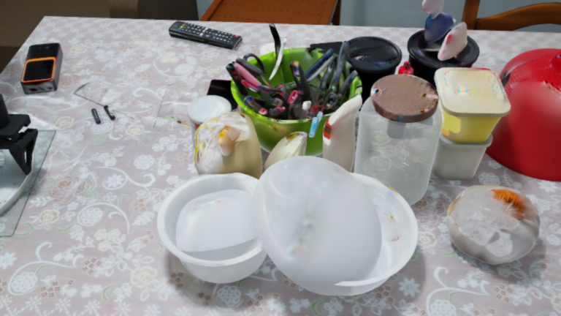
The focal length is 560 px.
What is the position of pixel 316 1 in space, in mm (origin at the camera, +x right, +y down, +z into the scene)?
(136, -591, 2111)

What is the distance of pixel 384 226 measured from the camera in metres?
0.91

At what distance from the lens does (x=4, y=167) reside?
1015 mm

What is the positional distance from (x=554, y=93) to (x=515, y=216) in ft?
0.90

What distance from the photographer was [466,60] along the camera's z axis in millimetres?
1020

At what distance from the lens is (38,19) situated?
212.5cm

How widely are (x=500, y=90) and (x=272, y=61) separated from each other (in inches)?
16.34

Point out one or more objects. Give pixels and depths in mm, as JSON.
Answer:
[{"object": "translucent dome", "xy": [332, 222], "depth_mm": 769}, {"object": "small bowl", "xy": [220, 226], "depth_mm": 794}]

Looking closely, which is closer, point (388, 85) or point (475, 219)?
point (475, 219)

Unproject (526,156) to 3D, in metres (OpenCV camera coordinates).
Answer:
(0.437, -0.003, 0.995)

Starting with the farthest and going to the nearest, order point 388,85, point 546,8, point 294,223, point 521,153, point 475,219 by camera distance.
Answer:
point 546,8, point 521,153, point 388,85, point 475,219, point 294,223

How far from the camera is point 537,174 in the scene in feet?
3.28

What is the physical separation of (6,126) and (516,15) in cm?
117.6

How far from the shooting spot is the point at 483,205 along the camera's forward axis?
2.678 feet

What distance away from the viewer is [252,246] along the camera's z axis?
0.90 meters

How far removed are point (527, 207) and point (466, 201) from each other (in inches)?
3.32

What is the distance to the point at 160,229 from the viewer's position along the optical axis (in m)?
0.82

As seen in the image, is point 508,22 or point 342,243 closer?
point 342,243
